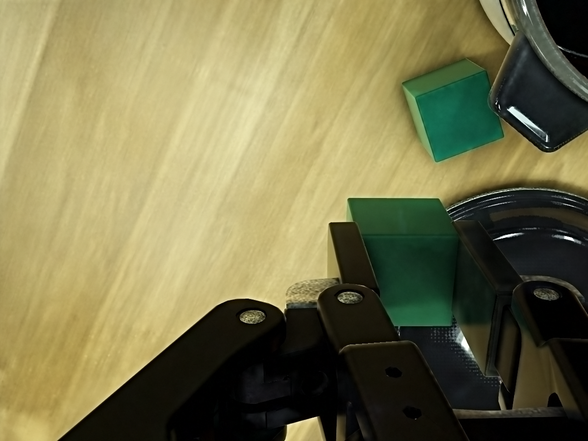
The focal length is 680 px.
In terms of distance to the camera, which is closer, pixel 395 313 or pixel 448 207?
pixel 395 313

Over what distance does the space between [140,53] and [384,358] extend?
0.599ft

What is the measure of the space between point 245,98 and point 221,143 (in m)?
0.020

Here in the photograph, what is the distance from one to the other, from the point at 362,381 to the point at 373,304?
29 millimetres

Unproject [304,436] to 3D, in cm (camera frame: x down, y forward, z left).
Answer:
(10.1, 31.9, -0.5)

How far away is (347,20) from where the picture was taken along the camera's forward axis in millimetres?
247

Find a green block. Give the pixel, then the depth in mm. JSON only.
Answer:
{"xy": [437, 110], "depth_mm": 235}

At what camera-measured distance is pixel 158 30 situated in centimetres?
24.6

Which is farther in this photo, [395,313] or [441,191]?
[441,191]

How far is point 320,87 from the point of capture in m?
0.256

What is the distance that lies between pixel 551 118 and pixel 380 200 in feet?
0.219

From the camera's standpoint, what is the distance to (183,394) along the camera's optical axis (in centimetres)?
10.0

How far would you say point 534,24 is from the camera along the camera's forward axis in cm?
19.3

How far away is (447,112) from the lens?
235mm

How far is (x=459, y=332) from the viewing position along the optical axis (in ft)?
0.896

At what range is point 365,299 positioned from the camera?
4.92 inches

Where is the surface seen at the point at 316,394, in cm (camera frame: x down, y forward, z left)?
(3.3, 12.8, -0.4)

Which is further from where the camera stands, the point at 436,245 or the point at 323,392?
the point at 436,245
